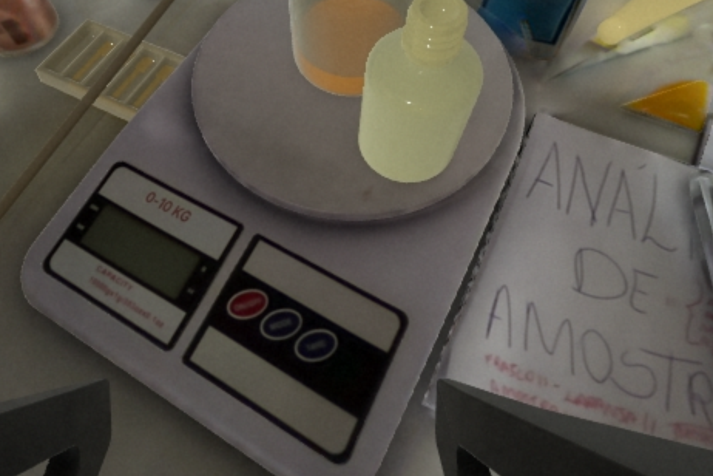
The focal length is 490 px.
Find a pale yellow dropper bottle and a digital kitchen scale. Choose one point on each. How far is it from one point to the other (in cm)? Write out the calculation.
Pale yellow dropper bottle: at (425, 96), depth ≈ 15.7 cm
Digital kitchen scale: at (164, 277), depth ≈ 20.1 cm
Gap across the image ≈ 11.8 cm
Depth gap = 20.1 - 15.7 = 4.4 cm
Distance = sqrt(gap across the image^2 + depth gap^2) = sqrt(11.8^2 + 4.4^2) = 12.6 cm
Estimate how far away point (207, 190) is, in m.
0.21
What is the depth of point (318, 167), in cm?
20.5
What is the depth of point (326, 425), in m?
0.17
